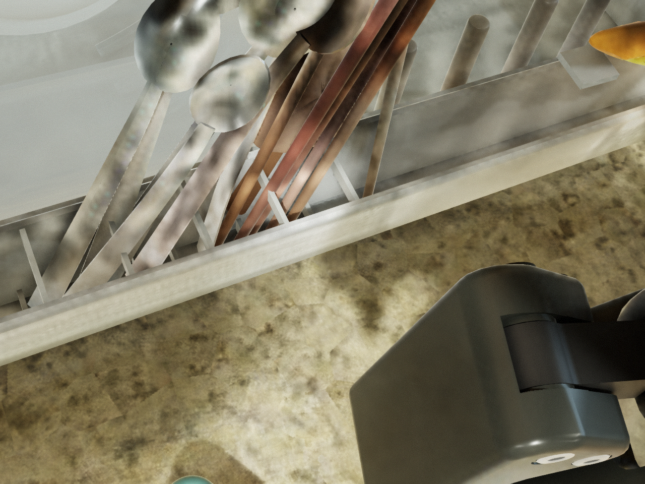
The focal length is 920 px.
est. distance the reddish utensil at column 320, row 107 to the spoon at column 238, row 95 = 4.2 centimetres
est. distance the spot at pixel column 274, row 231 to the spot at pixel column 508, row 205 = 19.3 centimetres
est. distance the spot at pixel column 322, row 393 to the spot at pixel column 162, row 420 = 7.8 centimetres
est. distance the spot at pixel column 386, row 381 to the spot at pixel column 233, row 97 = 18.8 centimetres
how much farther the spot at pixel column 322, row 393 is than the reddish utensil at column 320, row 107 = 9.3 centimetres
